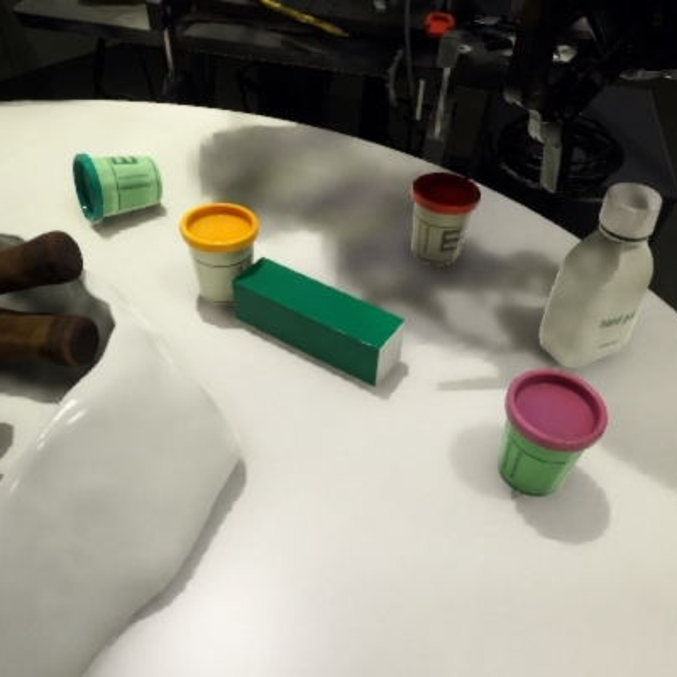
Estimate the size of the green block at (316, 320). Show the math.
Physical span ≈ 11.8 cm
Edge pixels: (231, 283), (399, 357)
Span in the image = sqrt((399 - 231)^2 + (357 - 283)^2) = 184 px
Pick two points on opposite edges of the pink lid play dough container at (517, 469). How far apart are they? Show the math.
Physical span ≈ 3.7 cm
Edge pixels: (499, 448), (565, 477)
Span in the image = sqrt((565 - 499)^2 + (477 - 448)^2) = 72 px
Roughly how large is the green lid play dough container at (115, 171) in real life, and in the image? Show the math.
Physical span ≈ 4.7 cm
Edge pixels: (101, 186), (160, 174)
Span in the image = sqrt((160 - 101)^2 + (186 - 174)^2) = 60 px
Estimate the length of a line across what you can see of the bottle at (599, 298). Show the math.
Physical span ≈ 5.9 cm
Edge pixels: (555, 282), (638, 313)
Span in the image = sqrt((638 - 555)^2 + (313 - 282)^2) = 89 px
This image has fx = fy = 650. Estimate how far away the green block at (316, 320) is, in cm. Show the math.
Depth = focal length * physical span / span in the image = 650 * 11.8 / 184 = 41.7 cm
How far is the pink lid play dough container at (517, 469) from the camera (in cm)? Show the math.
Depth = focal length * physical span / span in the image = 650 * 3.7 / 72 = 33.4 cm
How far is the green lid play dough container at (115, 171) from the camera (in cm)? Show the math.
Depth = focal length * physical span / span in the image = 650 * 4.7 / 60 = 50.9 cm
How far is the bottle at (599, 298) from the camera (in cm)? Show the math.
Depth = focal length * physical span / span in the image = 650 * 5.9 / 89 = 43.1 cm
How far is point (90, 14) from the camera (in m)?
0.690
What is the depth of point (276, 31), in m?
0.689
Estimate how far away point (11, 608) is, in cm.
24.9
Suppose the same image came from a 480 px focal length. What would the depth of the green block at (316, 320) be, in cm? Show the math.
Depth = focal length * physical span / span in the image = 480 * 11.8 / 184 = 30.8 cm
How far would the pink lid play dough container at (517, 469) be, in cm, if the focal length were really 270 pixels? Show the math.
Depth = focal length * physical span / span in the image = 270 * 3.7 / 72 = 13.9 cm
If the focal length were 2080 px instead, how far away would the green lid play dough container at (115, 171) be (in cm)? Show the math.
Depth = focal length * physical span / span in the image = 2080 * 4.7 / 60 = 162.9 cm
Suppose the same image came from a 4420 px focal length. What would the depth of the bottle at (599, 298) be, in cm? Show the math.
Depth = focal length * physical span / span in the image = 4420 * 5.9 / 89 = 293.0 cm
